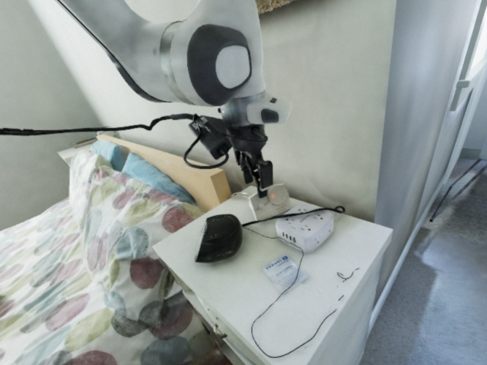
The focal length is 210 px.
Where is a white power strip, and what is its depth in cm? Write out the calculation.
Pixel: (302, 237)
Edges: (278, 238), (333, 227)
Span in pixels = √((333 − 278)² + (238 − 227)²) = 56 px
Actual span ≈ 12.4 cm
Distance from the camera = focal length × actual span / span in pixels = 210 × 12.4 / 56 = 46.5 cm
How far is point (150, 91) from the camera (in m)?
0.313
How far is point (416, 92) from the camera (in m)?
0.494
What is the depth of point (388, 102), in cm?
38.7
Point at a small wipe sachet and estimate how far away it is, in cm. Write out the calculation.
Pixel: (280, 271)
Edges: (271, 282), (295, 264)
Span in pixels = √((295 − 271)² + (282 − 264)²) = 30 px
Actual span ≈ 5.9 cm
Distance from the camera = focal length × actual span / span in pixels = 210 × 5.9 / 30 = 41.3 cm
